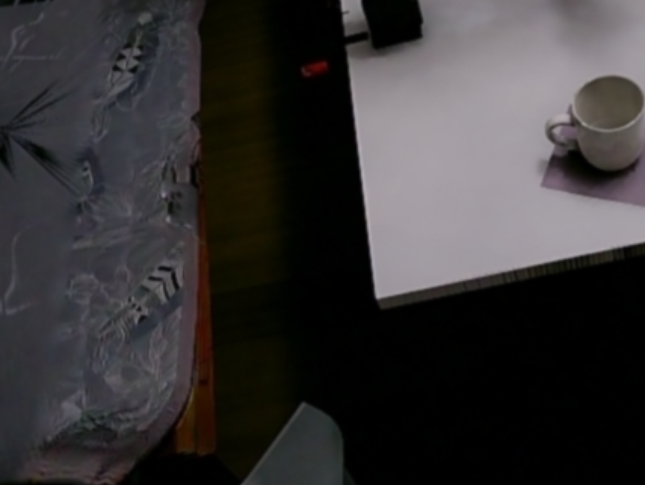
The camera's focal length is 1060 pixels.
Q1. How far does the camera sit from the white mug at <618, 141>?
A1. 1.11 meters

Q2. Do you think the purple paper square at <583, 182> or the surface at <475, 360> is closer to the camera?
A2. the purple paper square at <583, 182>

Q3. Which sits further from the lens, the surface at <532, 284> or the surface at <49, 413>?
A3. the surface at <532, 284>

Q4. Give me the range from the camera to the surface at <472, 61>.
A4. 1.30 meters

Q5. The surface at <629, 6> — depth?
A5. 1.28 meters

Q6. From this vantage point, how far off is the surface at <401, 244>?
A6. 1.19 meters

